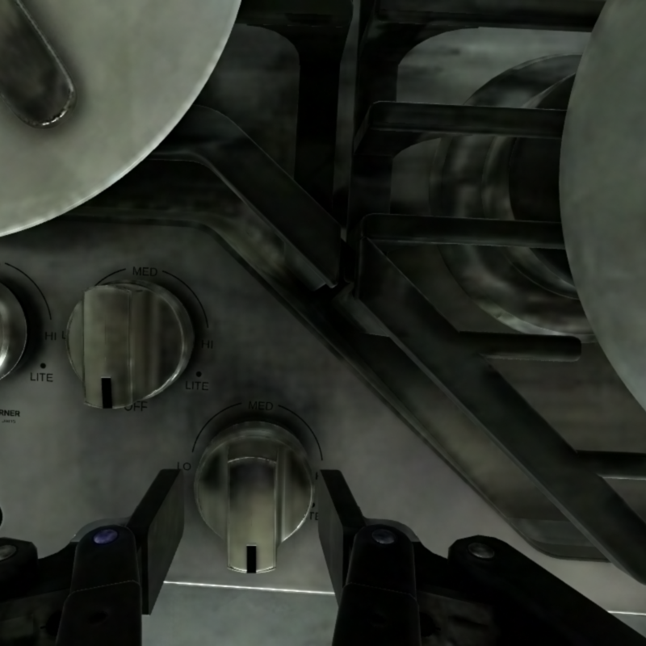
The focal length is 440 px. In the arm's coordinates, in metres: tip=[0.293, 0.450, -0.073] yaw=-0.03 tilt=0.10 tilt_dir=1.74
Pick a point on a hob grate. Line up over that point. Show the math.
Hob grate: pixel (316, 243)
Spot straight below the gripper: (254, 471)
Error right in the picture: about 0.021 m
Error up in the picture: about 0.080 m
Picture right, in the arm's axes = (cos(yaw), sin(yaw)) = (cos(-0.03), sin(-0.03)) = (1.000, -0.030)
Picture up, in the arm's axes = (-sin(yaw), cos(yaw)) = (0.030, 1.000)
Move = error right * picture right + error up * picture up = 0.021 * (1.000, -0.030) + 0.080 * (0.030, 1.000) = (0.023, 0.079) m
Goal = tip + move = (0.293, 0.450) + (0.023, 0.079) = (0.316, 0.529) m
Length of the move = sqrt(0.023^2 + 0.079^2) = 0.082 m
Lined up to begin with (within 0.02 m)? 0.082 >= 0.02, so no
